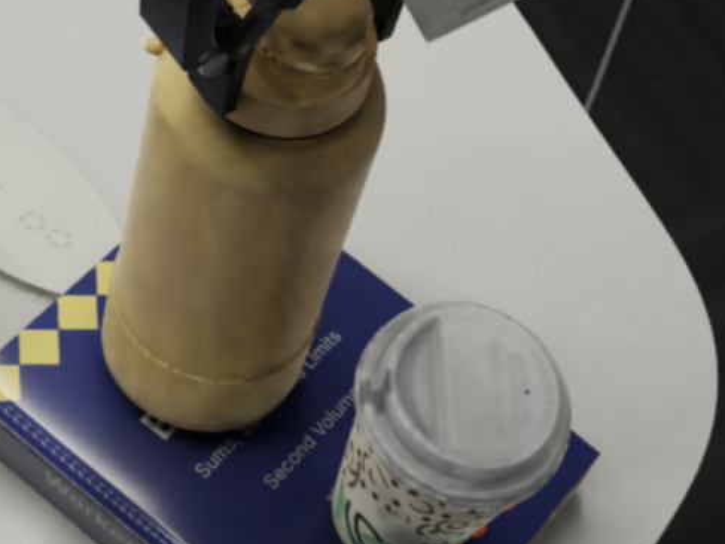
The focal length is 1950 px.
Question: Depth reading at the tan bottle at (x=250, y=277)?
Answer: 768 millimetres

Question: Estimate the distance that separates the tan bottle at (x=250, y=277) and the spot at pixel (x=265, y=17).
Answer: 148 millimetres

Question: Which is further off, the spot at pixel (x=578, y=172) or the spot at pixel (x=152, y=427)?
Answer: the spot at pixel (x=578, y=172)

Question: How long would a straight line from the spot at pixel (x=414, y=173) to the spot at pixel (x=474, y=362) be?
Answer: 277 millimetres

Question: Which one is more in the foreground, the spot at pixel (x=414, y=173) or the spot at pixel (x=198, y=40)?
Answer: the spot at pixel (x=198, y=40)

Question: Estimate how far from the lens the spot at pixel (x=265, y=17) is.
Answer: 648 millimetres

